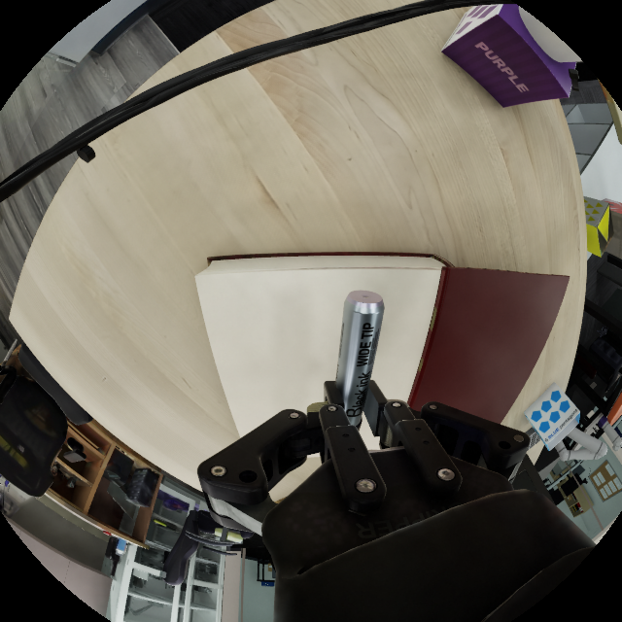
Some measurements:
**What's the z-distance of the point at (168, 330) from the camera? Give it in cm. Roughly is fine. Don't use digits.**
twenty-three centimetres

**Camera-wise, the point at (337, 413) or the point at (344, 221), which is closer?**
the point at (337, 413)

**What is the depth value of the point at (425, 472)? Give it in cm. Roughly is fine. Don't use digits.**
six centimetres

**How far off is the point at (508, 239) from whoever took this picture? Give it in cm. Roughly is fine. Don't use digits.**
twenty centimetres

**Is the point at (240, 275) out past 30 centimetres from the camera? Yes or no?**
no

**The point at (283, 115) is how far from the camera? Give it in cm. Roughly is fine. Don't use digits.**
fifteen centimetres

